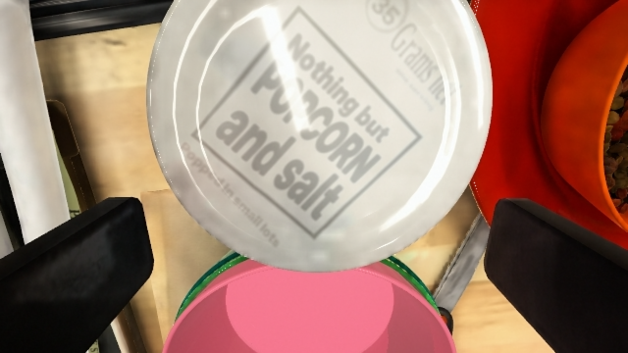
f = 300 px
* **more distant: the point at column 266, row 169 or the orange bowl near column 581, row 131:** The orange bowl near column 581, row 131
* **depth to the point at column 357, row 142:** 71 millimeters
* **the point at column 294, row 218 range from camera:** 77 millimeters
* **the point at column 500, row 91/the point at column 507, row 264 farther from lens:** The point at column 500, row 91
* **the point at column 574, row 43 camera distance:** 129 millimeters
